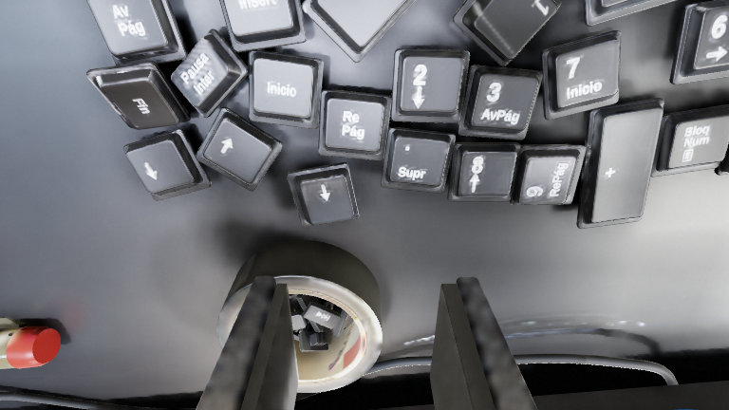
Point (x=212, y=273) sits 13.6 cm from the camera.
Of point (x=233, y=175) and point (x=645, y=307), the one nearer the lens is point (x=233, y=175).
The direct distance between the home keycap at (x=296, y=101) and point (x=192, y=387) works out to 13.3 cm.
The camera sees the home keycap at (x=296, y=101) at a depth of 9.8 cm.
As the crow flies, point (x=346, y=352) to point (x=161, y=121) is 9.2 cm.
